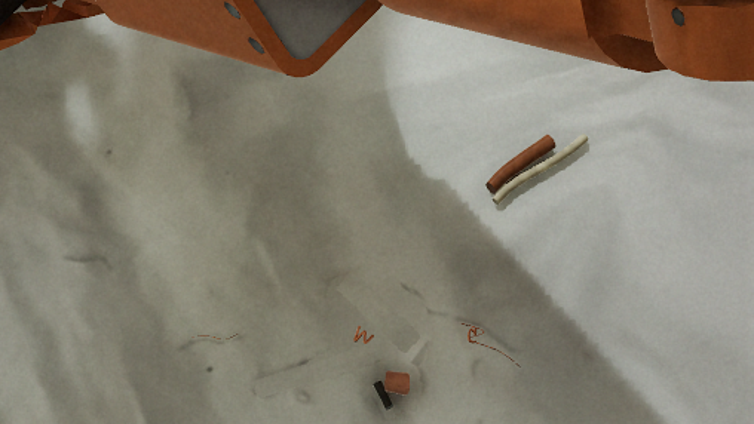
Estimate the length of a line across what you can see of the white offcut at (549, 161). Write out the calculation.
Actual span: about 3.4 cm
Edges: (492, 200), (587, 136)
Apparent span = sqrt((587 - 492)^2 + (200 - 136)^2) = 115 px
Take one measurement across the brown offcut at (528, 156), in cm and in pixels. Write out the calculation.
Actual span: about 2.4 cm
Edges: (486, 188), (553, 138)
Apparent span = sqrt((553 - 486)^2 + (188 - 138)^2) = 84 px
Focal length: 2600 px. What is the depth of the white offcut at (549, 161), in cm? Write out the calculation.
Depth = focal length * actual span / apparent span = 2600 * 3.4 / 115 = 76.9 cm
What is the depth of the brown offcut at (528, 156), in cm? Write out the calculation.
Depth = focal length * actual span / apparent span = 2600 * 2.4 / 84 = 74.3 cm
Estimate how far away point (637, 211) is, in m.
0.746
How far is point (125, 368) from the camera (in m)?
0.730
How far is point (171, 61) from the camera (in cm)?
76.7
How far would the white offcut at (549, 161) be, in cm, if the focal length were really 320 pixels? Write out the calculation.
Depth = focal length * actual span / apparent span = 320 * 3.4 / 115 = 9.5 cm
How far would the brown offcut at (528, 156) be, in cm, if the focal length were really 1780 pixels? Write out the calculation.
Depth = focal length * actual span / apparent span = 1780 * 2.4 / 84 = 50.9 cm
